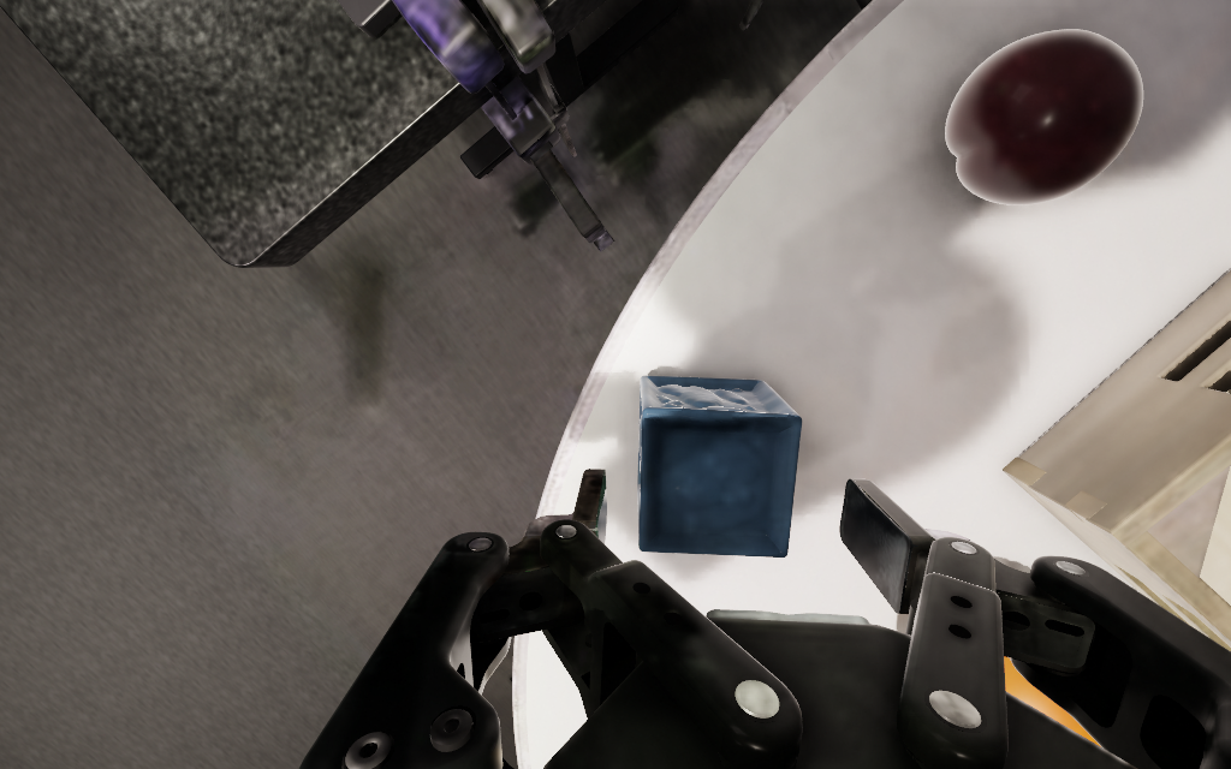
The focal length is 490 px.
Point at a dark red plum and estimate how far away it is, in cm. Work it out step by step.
Location: (1012, 123)
Opposite edges: (1019, 39), (1072, 192)
Span in the image = √((1072 - 1019)² + (192 - 39)²) = 162 px
Physical span ≈ 5.1 cm
Depth = focal length · physical span / span in the image = 490 · 5.1 / 162 = 15.4 cm
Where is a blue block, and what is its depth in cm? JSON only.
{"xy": [729, 498], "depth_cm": 17.4}
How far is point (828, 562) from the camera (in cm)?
23.6
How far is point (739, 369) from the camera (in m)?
0.214
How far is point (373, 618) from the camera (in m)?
1.535
